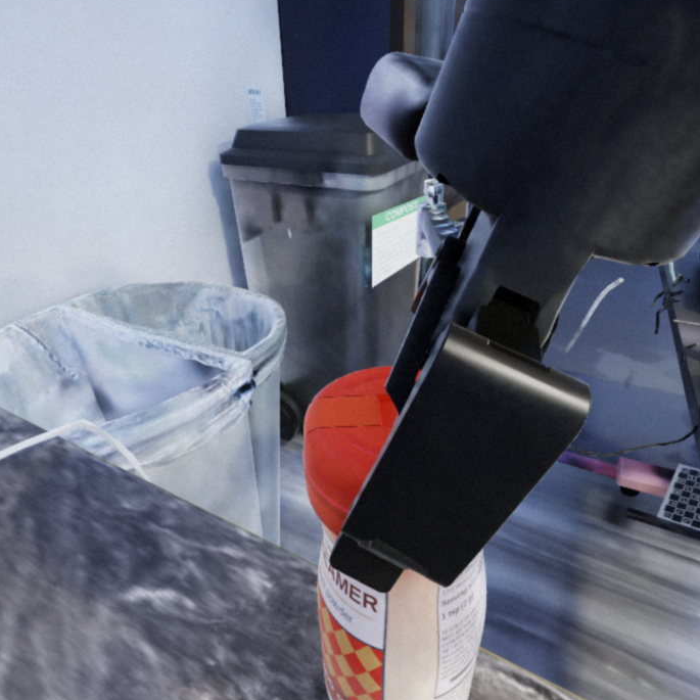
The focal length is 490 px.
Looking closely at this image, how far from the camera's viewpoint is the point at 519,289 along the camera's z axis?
0.10m

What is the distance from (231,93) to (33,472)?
4.158 feet

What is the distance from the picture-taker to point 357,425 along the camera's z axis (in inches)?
6.55

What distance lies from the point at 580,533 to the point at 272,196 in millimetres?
1250

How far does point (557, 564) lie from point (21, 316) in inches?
55.34

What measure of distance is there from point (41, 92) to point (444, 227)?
949mm

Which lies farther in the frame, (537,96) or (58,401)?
(58,401)

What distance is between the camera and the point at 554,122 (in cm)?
9.0

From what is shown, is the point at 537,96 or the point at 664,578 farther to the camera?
the point at 664,578

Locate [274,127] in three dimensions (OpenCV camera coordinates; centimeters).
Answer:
(-19.5, -57.3, 123.2)

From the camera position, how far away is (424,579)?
0.17 m

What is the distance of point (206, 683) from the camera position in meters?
0.27

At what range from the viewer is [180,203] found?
4.250 feet

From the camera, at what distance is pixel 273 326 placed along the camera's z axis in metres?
0.92

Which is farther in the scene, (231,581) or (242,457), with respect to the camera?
(242,457)

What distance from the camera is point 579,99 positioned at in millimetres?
87

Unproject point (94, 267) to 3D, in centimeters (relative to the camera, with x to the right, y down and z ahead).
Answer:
(-59.6, -19.3, 111.8)

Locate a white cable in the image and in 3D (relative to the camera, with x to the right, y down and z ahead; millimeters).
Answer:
[0, 456], at (-300, 91, 416)
